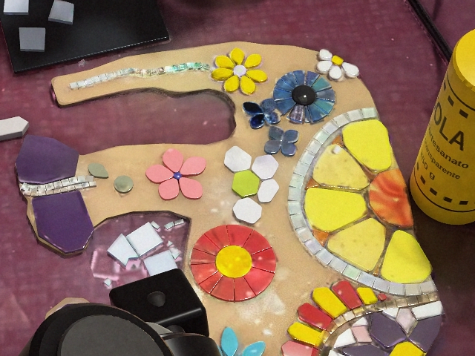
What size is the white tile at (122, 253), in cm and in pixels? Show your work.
True span ~ 1.8 cm
Endpoints: (113, 241), (128, 261)
Span in pixels = sqrt((128 - 113)**2 + (261 - 241)**2) = 25 px
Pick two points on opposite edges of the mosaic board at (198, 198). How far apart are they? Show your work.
True span ~ 27.7 cm
Endpoints: (24, 198), (409, 198)
Span in pixels = 409 - 24 = 385 px
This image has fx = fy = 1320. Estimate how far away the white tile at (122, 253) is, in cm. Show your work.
Depth = focal length * true span / span in pixels = 1320 * 1.8 / 25 = 95.0 cm
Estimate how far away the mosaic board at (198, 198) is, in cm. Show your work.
Depth = focal length * true span / span in pixels = 1320 * 27.7 / 385 = 95.0 cm
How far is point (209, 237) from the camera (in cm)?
92.7
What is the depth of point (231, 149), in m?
0.966
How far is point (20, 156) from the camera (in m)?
0.951
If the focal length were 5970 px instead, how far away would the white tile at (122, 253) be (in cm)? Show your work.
Depth = focal length * true span / span in pixels = 5970 * 1.8 / 25 = 429.8 cm
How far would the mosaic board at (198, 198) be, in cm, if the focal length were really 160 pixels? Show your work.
Depth = focal length * true span / span in pixels = 160 * 27.7 / 385 = 11.5 cm
